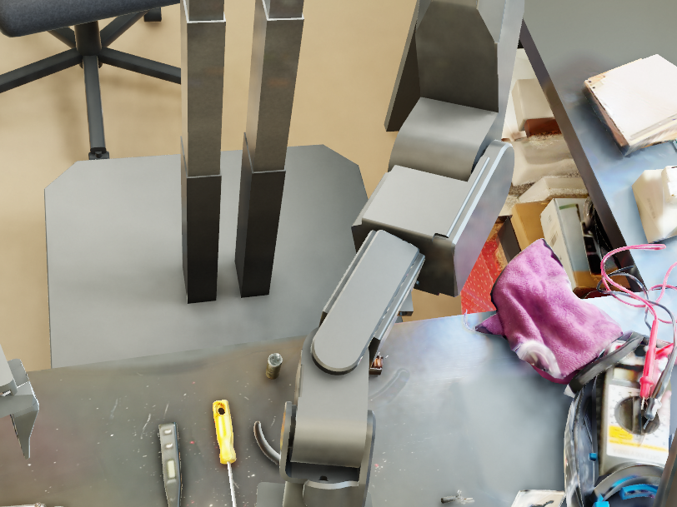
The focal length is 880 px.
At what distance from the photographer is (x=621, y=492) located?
0.855 metres

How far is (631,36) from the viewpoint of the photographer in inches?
52.26

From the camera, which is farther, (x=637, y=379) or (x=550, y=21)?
(x=550, y=21)

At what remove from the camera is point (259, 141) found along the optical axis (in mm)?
1227

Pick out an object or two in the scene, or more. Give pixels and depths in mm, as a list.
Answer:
- purple cloth [540, 337]: 934 mm
- beige faceted block [660, 218]: 1077 mm
- multimeter [646, 406]: 894 mm
- white square slab [632, 106]: 1191 mm

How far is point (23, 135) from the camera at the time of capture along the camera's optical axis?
200.5 centimetres

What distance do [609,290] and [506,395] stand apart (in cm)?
19.8

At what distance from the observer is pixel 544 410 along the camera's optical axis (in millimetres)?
946

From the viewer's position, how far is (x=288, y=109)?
1184mm

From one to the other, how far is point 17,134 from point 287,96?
107.1 cm

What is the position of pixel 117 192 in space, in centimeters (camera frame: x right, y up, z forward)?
(-41.5, 11.4, 165.6)

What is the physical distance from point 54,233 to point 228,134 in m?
0.614

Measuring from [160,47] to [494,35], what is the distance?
5.129 feet

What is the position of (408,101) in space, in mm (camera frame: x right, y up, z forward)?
(168, 362, 2093)

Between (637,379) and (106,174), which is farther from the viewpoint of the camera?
(106,174)

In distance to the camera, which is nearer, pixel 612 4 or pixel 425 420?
pixel 425 420

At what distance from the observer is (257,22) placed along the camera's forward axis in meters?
1.117

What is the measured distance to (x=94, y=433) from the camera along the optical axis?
0.864 m
